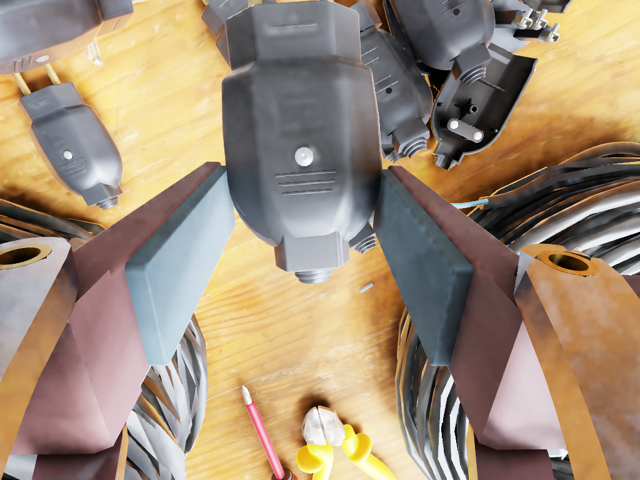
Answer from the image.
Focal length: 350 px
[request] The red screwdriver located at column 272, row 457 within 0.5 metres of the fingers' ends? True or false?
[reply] True
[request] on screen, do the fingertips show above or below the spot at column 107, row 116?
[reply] Below
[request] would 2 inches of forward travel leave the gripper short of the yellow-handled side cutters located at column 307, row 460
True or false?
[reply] True
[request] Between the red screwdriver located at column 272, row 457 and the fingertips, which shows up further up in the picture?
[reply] The fingertips
